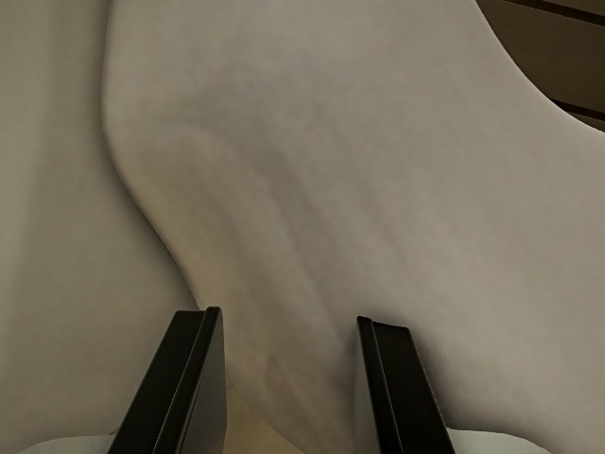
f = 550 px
Prompt: Please report the distance between the lens and the spot at pixel column 198, row 151. [inches]
Response: Estimated at 3.4 inches.

Prompt: Looking at this photo, would you say the spot at pixel column 368, row 373 is nearer to the camera than the spot at pixel column 153, row 200? Yes or no?
Response: Yes

Prompt: Which has more distance from the camera: the spot at pixel column 381, row 449 or the spot at pixel column 323, row 239?
Response: The spot at pixel column 323, row 239 is the more distant one.

Prompt: At what distance from the camera does the spot at pixel column 395, row 306 appear in inches?
Response: Maybe 2.9 inches.

